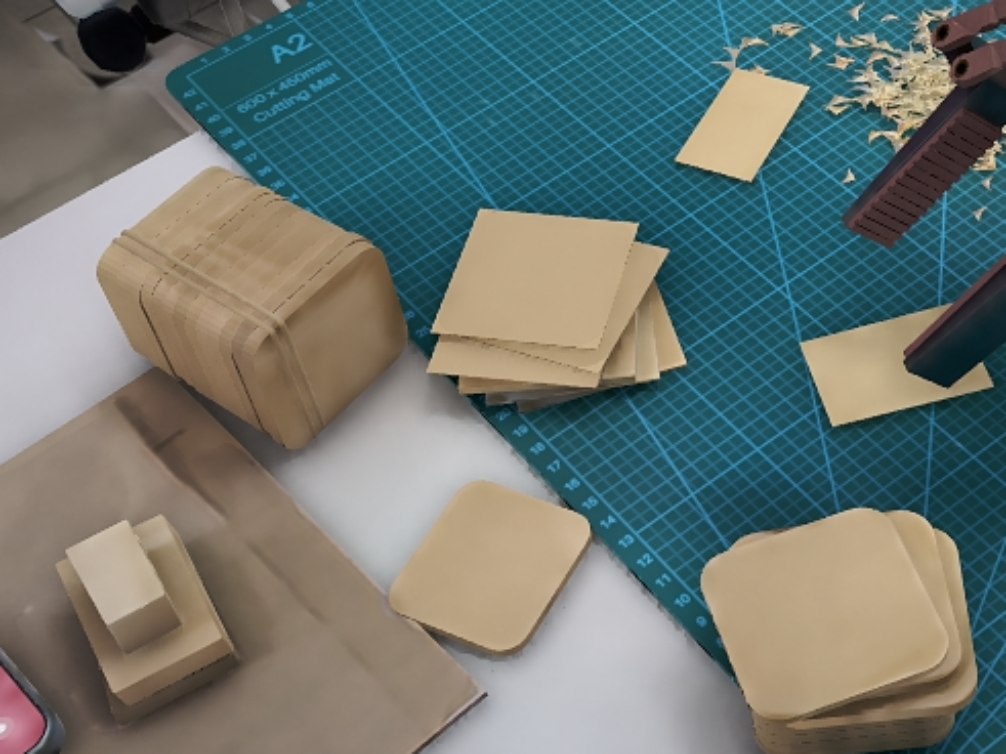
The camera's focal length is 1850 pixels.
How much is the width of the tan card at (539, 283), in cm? 6.0
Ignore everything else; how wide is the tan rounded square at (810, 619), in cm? 5.9
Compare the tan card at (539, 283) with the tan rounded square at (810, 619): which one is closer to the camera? tan rounded square
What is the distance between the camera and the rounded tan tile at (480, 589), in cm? 58.7
